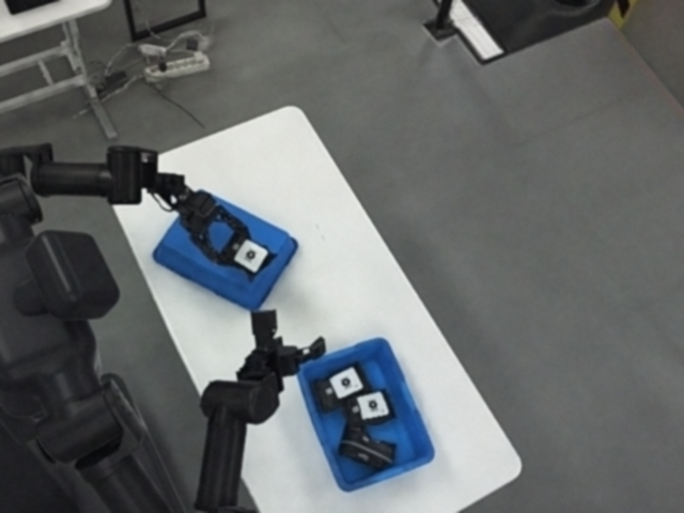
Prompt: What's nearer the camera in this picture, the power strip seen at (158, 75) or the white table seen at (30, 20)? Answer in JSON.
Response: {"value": "white table"}

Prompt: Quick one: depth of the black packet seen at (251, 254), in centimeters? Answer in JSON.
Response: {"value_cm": 188}

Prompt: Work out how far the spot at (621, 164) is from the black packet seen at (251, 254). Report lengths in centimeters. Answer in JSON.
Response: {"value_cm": 201}

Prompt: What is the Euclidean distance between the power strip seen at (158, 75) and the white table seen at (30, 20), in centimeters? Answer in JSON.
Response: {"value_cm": 85}

